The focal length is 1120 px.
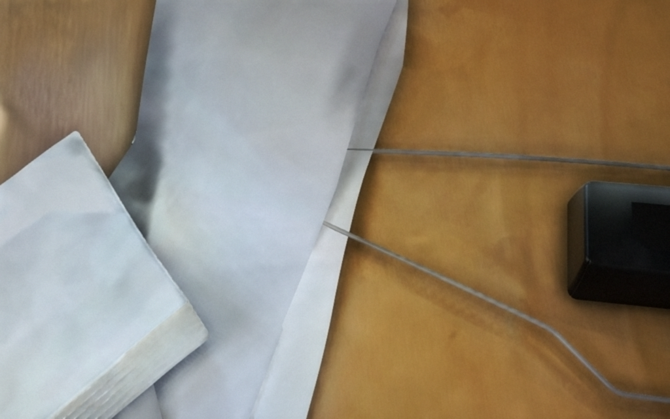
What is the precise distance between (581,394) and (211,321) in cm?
16.6

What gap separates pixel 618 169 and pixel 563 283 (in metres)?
0.07

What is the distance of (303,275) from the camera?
1.669ft

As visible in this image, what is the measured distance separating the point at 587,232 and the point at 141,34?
24.9 centimetres

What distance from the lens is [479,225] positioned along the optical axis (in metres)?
0.53

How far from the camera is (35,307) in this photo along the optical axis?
47.1 cm

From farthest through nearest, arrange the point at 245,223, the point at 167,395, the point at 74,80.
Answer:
1. the point at 74,80
2. the point at 245,223
3. the point at 167,395

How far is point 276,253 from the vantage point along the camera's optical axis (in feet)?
1.69

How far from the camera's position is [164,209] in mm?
524

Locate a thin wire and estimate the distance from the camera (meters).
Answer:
[568, 346], 0.490 meters

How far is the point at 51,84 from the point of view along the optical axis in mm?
563

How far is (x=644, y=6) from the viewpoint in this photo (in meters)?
0.60

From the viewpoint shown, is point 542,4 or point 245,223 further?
point 542,4

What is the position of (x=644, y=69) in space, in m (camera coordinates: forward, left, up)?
(0.581, -0.161, 0.073)

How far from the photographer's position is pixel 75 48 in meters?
0.57

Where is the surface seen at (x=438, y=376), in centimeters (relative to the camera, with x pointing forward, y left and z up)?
(49.3, -4.5, -7.3)

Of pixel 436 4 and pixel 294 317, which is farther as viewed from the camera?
pixel 436 4

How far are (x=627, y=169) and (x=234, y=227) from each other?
0.20 m
